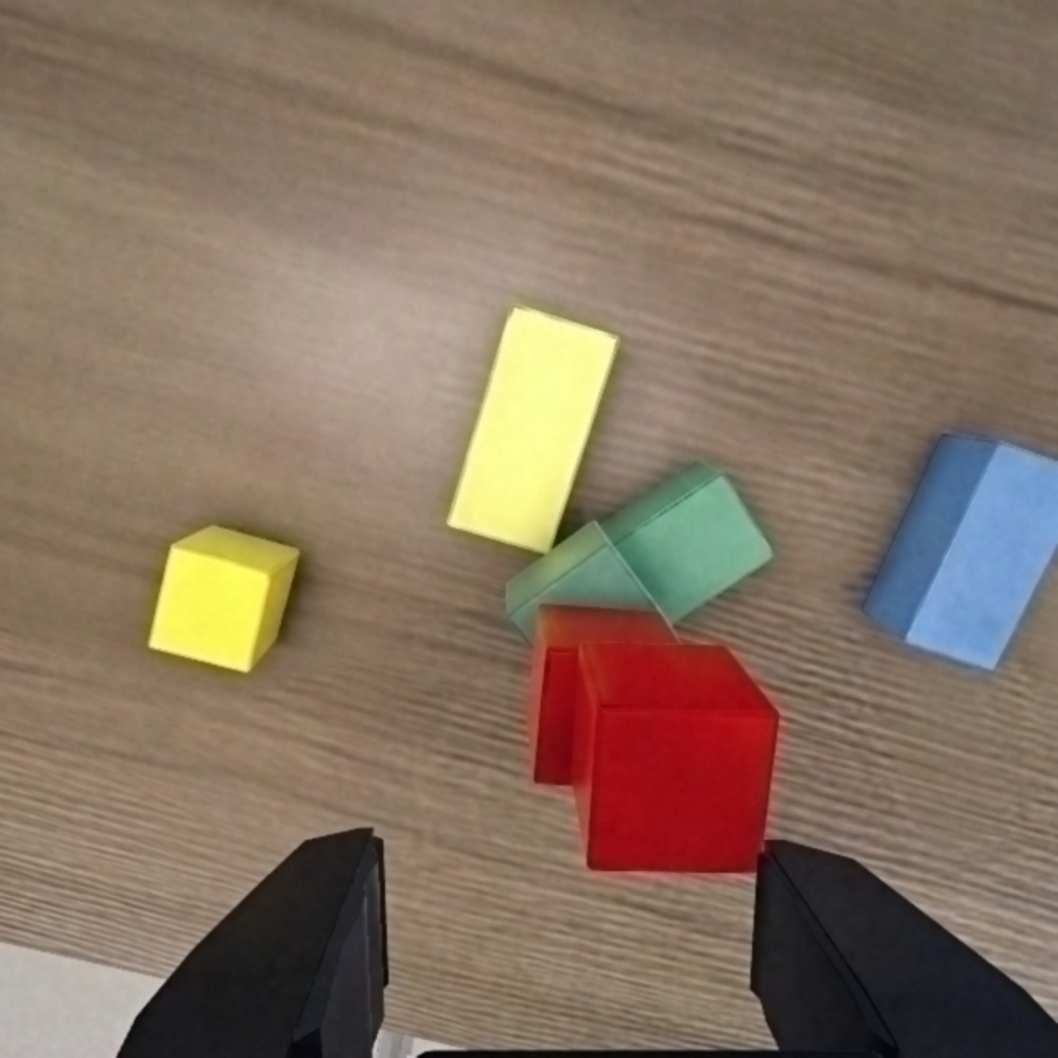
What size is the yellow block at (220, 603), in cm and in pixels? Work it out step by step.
Real size ≈ 4.0 cm
Endpoints: (205, 662), (239, 532)
Size in the image = sqrt((239 - 205)^2 + (662 - 532)^2) = 134 px
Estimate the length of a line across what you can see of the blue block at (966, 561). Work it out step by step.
Real size ≈ 6.0 cm
Endpoints: (926, 649), (1019, 446)
Size in the image = sqrt((1019 - 926)^2 + (649 - 446)^2) = 223 px
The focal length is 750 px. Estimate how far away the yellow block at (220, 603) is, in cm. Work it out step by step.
Depth = focal length * real size / size in the image = 750 * 4.0 / 134 = 22.4 cm
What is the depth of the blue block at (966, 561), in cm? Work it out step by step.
Depth = focal length * real size / size in the image = 750 * 6.0 / 223 = 20.2 cm
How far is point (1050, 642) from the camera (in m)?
0.241
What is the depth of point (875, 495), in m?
0.230
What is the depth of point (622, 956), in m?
0.260
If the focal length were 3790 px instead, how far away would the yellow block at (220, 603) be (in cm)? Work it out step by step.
Depth = focal length * real size / size in the image = 3790 * 4.0 / 134 = 113.1 cm
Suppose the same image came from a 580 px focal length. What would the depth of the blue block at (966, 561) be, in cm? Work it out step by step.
Depth = focal length * real size / size in the image = 580 * 6.0 / 223 = 15.6 cm
